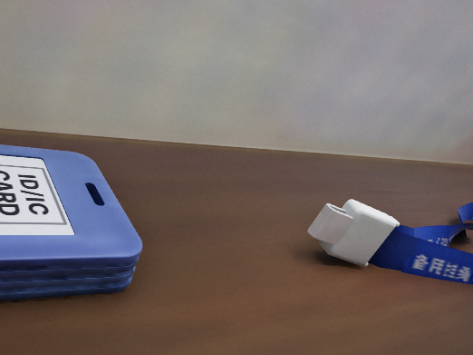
How far is the white clip located at (x=353, y=229) from me, looking through this camera? (Unit: m) A rough figure will do. Number only.
0.20
how wide the white clip located at (x=353, y=229) is? (Unit: m) A rough figure will do. Number only.
0.03
